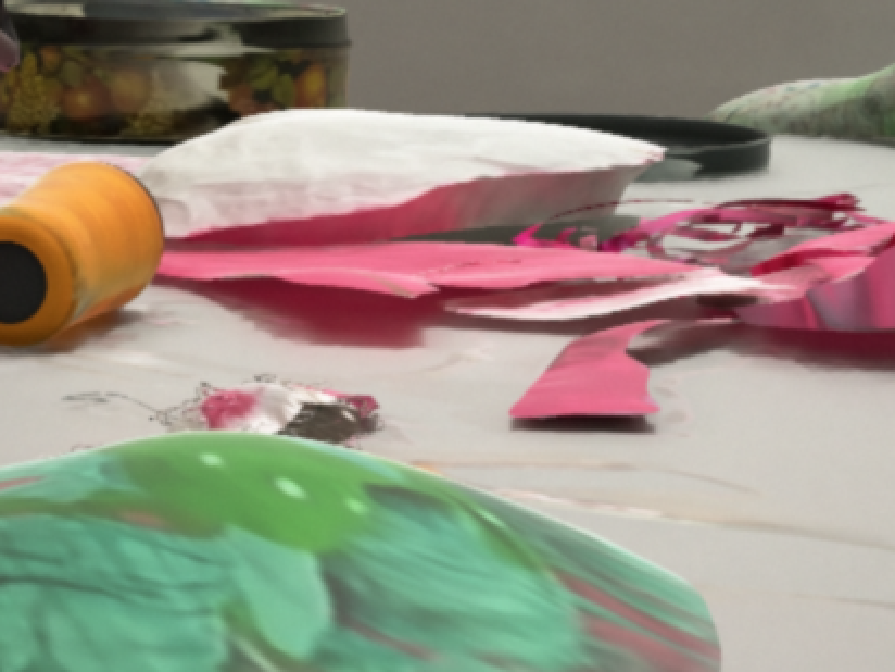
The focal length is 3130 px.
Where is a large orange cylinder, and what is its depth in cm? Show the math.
Location: (103, 257)
Opposite edges: (23, 191), (87, 319)
Size in pixels = √((87 − 23)² + (319 − 191)²) = 143 px
True size ≈ 4.4 cm
Distance from the camera = focal length × true size ÷ size in pixels = 3130 × 4.4 ÷ 143 = 96.3 cm
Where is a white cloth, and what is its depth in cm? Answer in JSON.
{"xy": [422, 192], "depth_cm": 113.9}
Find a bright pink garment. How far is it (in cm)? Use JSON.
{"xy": [893, 288], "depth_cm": 92.2}
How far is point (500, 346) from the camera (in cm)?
95.9
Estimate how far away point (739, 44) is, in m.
2.11
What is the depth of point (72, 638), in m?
0.46
